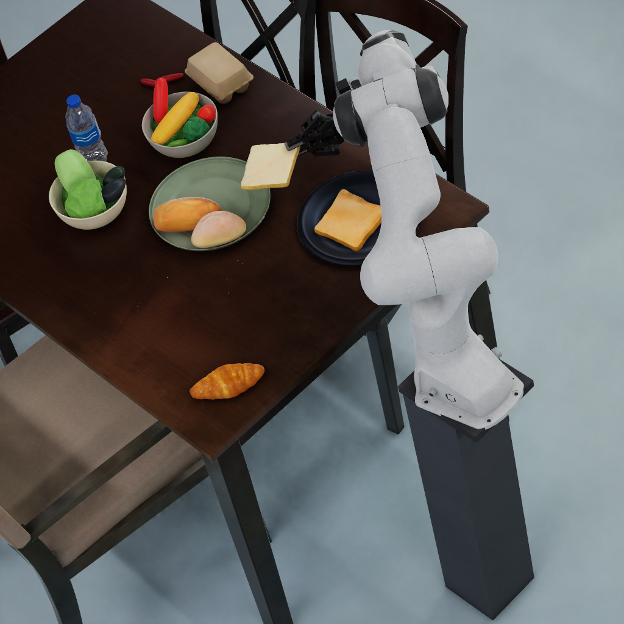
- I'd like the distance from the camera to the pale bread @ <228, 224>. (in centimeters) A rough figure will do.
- 465 cm
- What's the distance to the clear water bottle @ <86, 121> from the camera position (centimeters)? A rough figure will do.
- 477 cm
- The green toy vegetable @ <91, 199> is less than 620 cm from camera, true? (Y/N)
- Y
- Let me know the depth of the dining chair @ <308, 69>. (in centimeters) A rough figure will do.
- 508 cm
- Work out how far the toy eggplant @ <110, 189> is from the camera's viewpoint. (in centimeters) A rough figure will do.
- 474 cm
